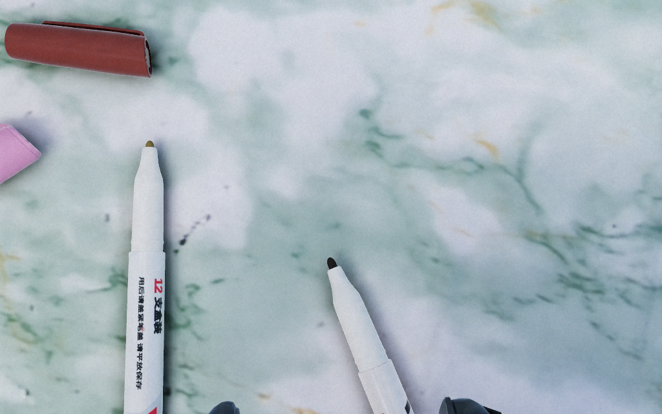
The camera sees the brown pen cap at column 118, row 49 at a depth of 199 mm.
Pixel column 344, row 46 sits 212 mm from the camera.
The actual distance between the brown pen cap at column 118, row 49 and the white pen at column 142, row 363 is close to 89 mm.
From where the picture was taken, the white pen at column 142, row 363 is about 188 mm away.
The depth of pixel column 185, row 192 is 205 mm.
